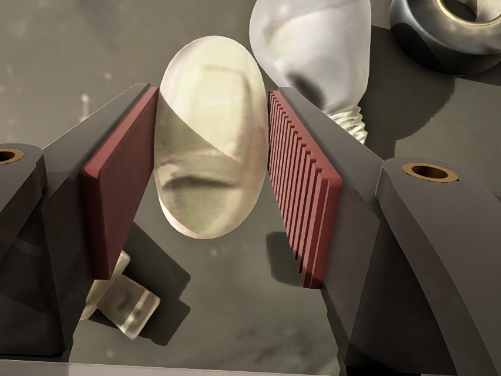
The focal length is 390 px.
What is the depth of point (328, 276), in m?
0.064
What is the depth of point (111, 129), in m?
0.078
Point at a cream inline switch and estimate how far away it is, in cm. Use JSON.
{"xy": [230, 109], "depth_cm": 10.9}
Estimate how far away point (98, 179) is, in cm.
6.0
